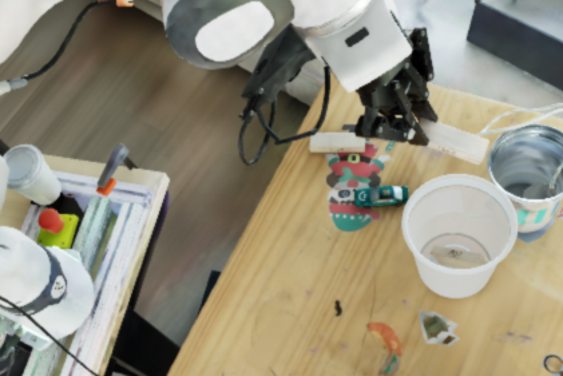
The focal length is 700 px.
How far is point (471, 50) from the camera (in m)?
1.64
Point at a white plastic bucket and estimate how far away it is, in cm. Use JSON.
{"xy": [431, 214], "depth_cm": 83.7}
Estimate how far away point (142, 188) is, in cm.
132.0
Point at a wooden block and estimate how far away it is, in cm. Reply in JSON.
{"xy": [455, 145], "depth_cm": 75.4}
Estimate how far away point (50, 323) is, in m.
1.17
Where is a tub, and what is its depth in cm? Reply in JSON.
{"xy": [28, 161], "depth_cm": 127.4}
